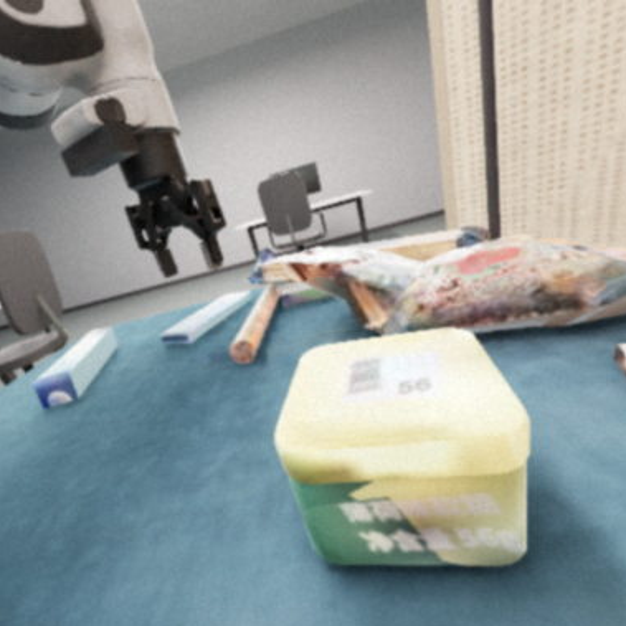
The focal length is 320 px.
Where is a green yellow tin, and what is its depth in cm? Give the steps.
Location: (408, 529)
Endpoints: (305, 528), (526, 512)
Apparent size = √((526 − 305)² + (528 − 512)²) = 222 px
Physical size ≈ 7.1 cm
Distance = focal length × physical size ÷ apparent size = 320 × 7.1 ÷ 222 = 10.2 cm
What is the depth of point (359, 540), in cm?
11.0
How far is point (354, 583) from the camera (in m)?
0.113
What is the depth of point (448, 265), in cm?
25.6
